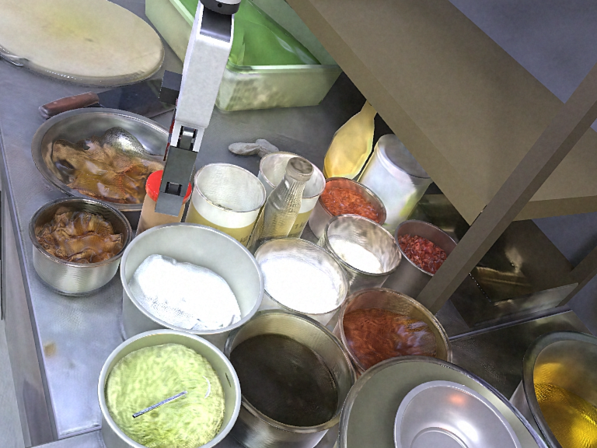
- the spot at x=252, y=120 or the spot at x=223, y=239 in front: the spot at x=223, y=239
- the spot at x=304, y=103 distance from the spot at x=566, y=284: 0.712 m
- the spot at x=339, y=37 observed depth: 1.043 m
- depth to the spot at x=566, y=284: 1.144 m
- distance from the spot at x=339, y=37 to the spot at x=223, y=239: 0.436 m
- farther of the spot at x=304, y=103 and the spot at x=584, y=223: the spot at x=304, y=103
